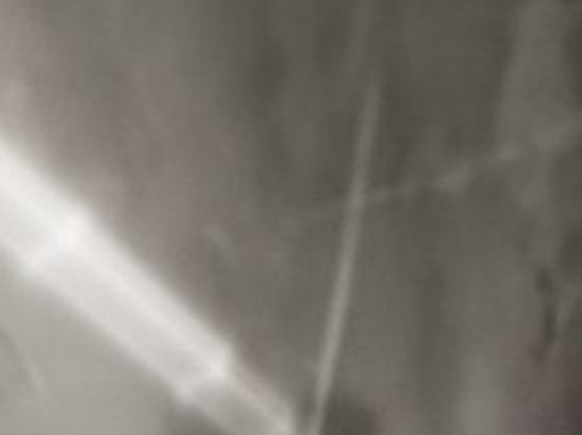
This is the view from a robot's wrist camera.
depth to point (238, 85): 0.068 m
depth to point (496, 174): 0.072 m
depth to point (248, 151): 0.072 m
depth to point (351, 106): 0.069 m
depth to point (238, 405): 0.088 m
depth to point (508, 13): 0.065 m
